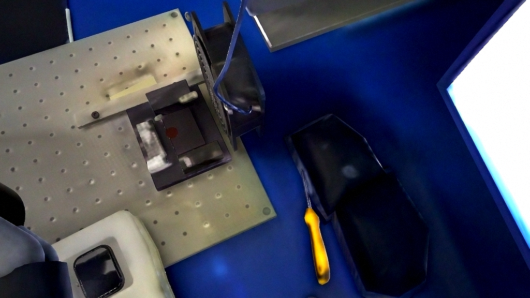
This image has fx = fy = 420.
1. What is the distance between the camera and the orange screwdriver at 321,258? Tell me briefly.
45.4 cm from the camera.
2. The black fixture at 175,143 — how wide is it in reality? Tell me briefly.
9.5 cm
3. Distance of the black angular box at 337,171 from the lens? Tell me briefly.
Estimated at 48.3 cm.
